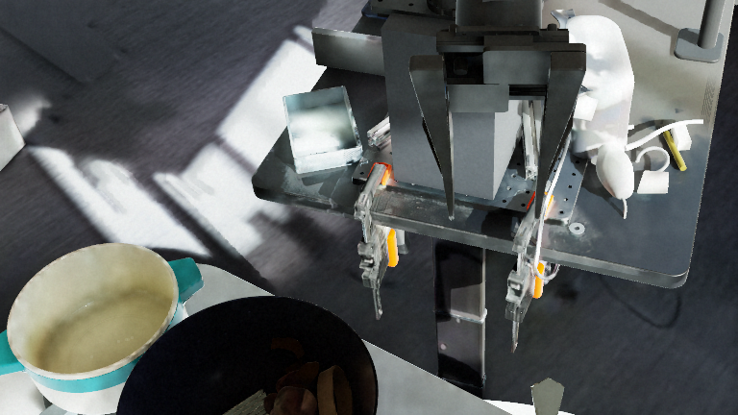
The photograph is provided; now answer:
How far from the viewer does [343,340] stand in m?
0.603

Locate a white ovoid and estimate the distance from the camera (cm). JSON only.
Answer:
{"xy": [612, 176], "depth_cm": 112.3}

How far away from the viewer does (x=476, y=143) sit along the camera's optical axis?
3.571 ft

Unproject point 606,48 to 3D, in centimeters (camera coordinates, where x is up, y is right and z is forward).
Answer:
(21.4, 32.0, 116.4)

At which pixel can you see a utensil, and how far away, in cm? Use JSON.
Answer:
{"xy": [551, 397], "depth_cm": 56.9}

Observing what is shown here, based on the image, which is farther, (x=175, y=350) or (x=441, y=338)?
(x=441, y=338)

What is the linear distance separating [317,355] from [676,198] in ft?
2.257

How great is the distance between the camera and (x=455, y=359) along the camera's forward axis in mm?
1467

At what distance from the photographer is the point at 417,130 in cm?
111.0

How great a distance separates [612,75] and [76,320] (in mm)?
742

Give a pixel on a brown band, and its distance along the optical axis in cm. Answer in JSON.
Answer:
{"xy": [327, 388], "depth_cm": 58.7}

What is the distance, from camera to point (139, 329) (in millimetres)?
687

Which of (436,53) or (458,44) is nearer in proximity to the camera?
(458,44)

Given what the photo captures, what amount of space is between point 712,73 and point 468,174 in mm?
468

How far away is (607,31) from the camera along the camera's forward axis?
1.193 meters

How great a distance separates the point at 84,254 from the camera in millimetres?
676

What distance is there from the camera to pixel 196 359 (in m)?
0.625

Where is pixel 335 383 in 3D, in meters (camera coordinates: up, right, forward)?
(-0.125, -0.023, 0.612)

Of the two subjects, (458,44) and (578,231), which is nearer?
(458,44)

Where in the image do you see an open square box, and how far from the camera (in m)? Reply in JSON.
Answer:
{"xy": [315, 130], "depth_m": 1.300}

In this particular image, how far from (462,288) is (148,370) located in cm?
79.0
